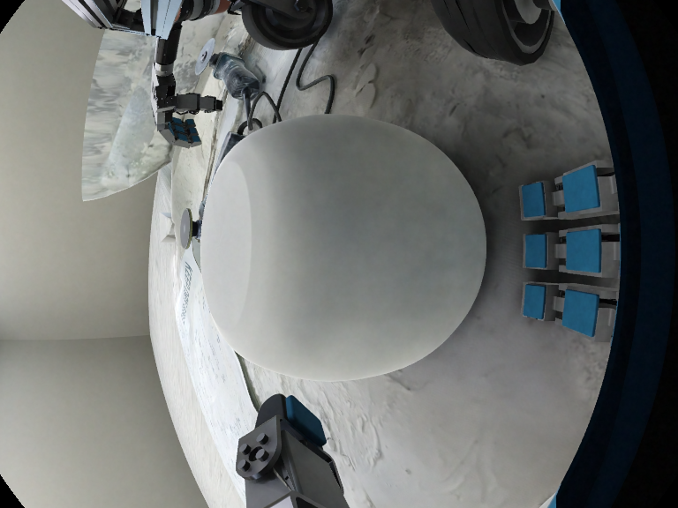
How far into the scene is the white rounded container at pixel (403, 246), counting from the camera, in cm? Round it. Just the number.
14
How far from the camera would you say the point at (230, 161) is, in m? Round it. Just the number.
0.16
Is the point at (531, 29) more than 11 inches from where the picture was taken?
Nope.
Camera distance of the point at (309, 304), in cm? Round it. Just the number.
13
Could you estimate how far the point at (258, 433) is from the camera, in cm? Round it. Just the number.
8
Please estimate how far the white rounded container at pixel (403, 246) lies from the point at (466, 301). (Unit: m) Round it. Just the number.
0.08
